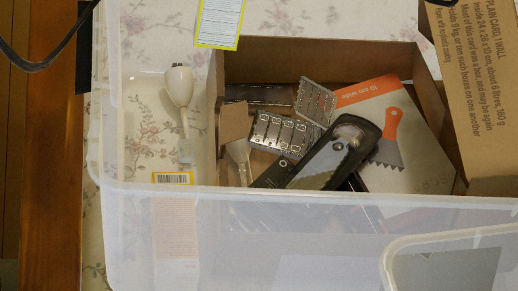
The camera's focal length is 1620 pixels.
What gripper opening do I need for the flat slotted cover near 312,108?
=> about 0.05 meters
